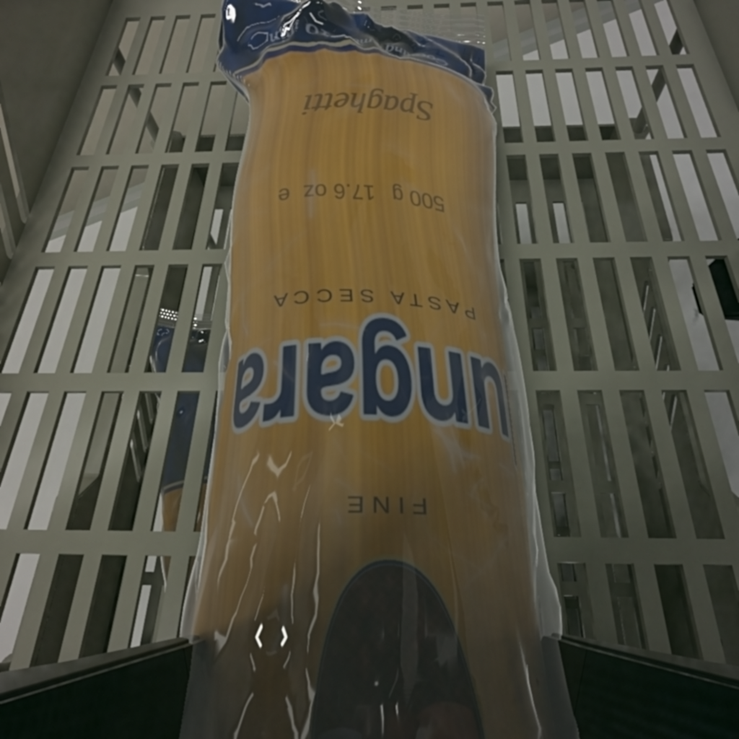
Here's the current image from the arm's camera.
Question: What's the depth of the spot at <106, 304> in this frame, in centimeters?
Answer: It's about 41.7 centimeters away.

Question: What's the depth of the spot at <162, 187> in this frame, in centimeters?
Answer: 26.1 centimeters from the camera.

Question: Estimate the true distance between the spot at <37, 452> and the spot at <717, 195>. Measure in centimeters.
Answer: Around 19.9 centimeters, point to point.

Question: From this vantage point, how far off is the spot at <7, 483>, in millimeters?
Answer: 357 millimeters from the camera.

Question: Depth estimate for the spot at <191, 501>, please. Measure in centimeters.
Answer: The spot at <191, 501> sits about 12.5 centimeters away.

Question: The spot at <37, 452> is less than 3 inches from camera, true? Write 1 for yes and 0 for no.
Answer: 0

